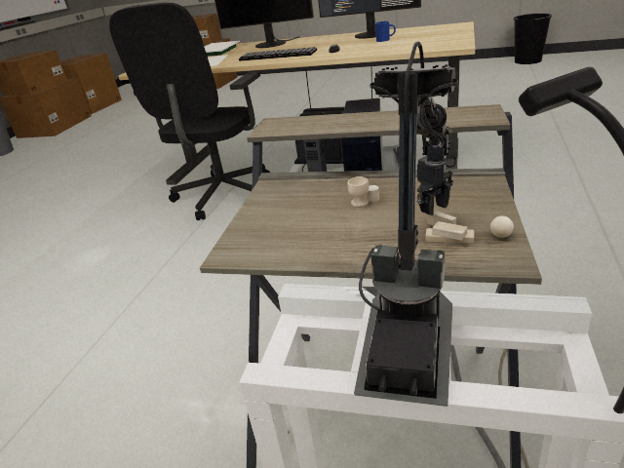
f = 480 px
Question: how far is it the wooden goblet near <356, 183> to the light wooden block near <470, 238>
Give it in inches. Digits only.
Answer: 12.1

Question: Which one is farther, camera-wise: the wooden goblet near <356, 183> or the cream ball near <506, 227>?
Answer: wooden goblet

Question: Estimate the distance from the camera to point <612, 436>. Give it in inches. Digits only.
Answer: 23.4

Question: Which is farther out, the light wooden block near <470, 238> or point <370, 55>?
Answer: point <370, 55>

Question: distance camera point <404, 106>
Give it in inches. Digits only.
Answer: 24.5

Question: Along the viewing direction, how far away is point <541, 331> in inches? Digits only.
Answer: 30.6

Question: Say the depth of point <455, 57>. Give it in inches. Digits only.
Answer: 103.2

